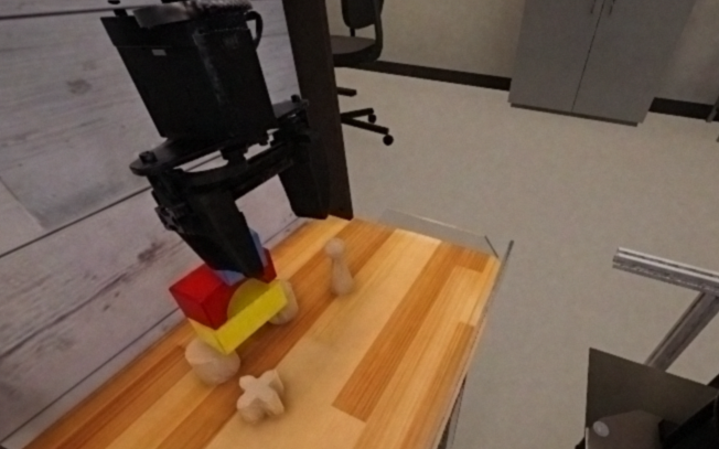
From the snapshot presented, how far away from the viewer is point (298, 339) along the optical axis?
31.0 centimetres

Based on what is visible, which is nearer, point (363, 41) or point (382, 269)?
point (382, 269)

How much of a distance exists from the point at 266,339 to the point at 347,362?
78 mm

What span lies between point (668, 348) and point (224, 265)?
534mm

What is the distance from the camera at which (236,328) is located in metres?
0.269

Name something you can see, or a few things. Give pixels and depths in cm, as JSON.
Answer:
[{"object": "red bridge block", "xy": [213, 302], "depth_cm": 24.6}, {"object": "wooden cylinder", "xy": [218, 367], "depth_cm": 27.6}, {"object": "wooden cross block", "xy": [251, 409], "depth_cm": 24.4}, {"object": "yellow block", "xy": [248, 305], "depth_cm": 27.2}]

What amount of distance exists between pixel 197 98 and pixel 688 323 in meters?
0.535

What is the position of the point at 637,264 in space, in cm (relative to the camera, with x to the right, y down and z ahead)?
(33.6, 4.9, 34.4)

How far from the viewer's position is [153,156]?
0.145 metres

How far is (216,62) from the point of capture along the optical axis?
153 mm

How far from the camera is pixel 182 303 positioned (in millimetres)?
254

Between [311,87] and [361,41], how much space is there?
170.5 cm

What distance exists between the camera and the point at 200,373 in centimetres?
27.7

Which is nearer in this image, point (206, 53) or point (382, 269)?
point (206, 53)

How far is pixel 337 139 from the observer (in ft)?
1.293

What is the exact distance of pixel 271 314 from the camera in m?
0.294

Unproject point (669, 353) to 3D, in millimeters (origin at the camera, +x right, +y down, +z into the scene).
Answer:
(431, 179, 377)

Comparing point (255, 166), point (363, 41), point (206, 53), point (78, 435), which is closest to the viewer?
point (206, 53)
